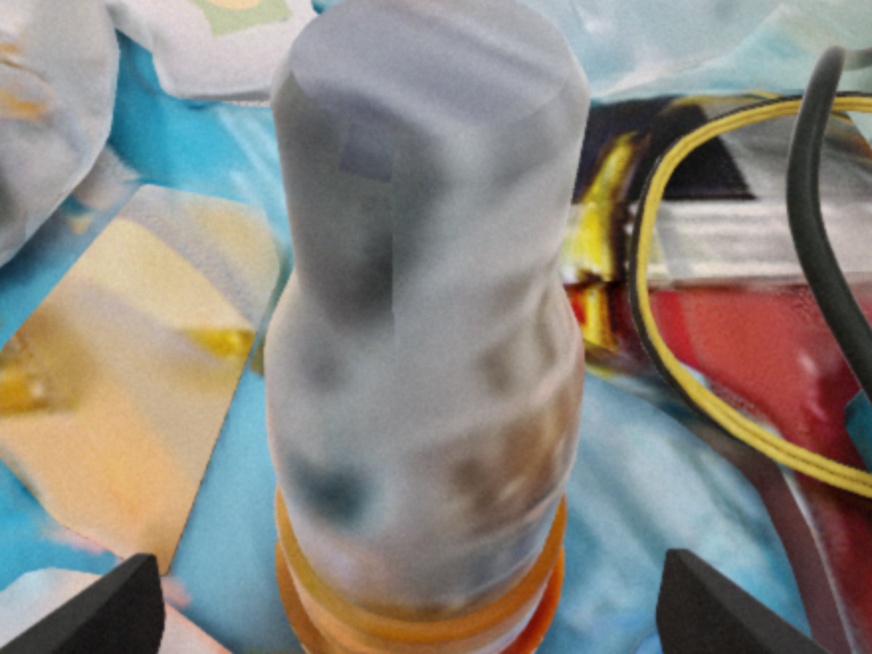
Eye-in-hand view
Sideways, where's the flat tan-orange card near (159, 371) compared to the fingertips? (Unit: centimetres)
6.3 cm left
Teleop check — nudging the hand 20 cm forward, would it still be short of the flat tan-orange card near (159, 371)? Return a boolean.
False
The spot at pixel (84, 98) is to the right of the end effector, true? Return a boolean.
False
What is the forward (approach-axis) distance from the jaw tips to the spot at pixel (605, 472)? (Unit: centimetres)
Roughly 5.1 cm
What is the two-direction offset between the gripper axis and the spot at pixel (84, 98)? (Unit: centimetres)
9.5 cm left; 5.4 cm up
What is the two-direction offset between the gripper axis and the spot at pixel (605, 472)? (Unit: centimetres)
4.3 cm right; 1.8 cm down
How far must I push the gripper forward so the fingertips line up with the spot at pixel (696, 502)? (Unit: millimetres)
Roughly 45 mm
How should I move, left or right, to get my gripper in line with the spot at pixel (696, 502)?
Right
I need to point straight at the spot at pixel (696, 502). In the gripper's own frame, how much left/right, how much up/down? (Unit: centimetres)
6.2 cm right; 2.1 cm down
